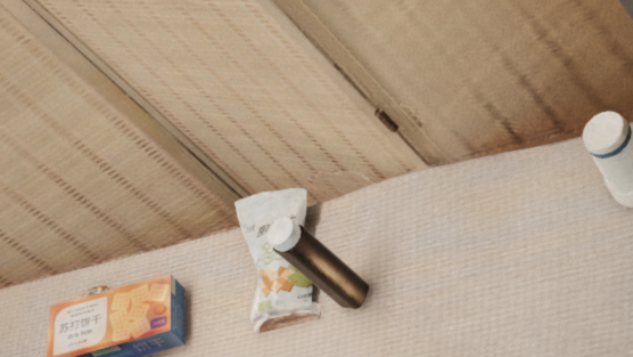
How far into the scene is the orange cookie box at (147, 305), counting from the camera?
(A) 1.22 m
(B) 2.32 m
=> (B)
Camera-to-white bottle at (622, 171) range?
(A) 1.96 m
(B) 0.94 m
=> (A)
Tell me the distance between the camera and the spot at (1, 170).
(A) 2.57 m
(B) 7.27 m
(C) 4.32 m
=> (A)
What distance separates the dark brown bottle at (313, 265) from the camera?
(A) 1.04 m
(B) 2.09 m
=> (B)
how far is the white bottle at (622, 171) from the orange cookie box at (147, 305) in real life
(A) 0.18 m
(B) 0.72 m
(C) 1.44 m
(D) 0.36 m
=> (B)
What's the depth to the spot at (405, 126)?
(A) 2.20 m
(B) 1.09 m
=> (A)
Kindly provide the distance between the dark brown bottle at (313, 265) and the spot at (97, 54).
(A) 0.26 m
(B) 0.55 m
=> (B)
